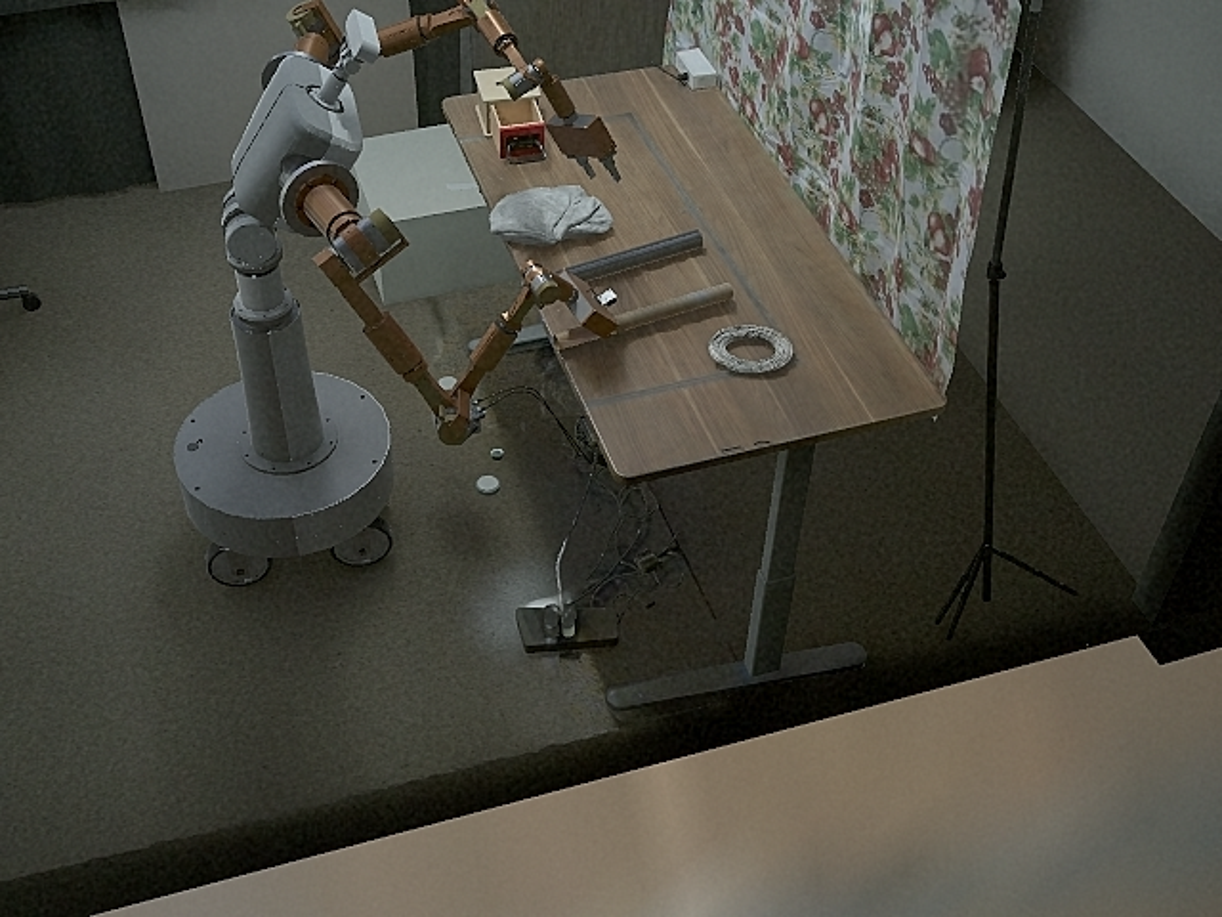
| distance from camera to the drawer at pixel (526, 117) (feet) | 12.3 |
| the wrinkled grey cloth actual length (feet) | 0.9 |
| the coiled cord-the white box at pixel (703, 75) closer to camera | coiled cord |
| the coiled cord breadth (feet) | 0.6 |
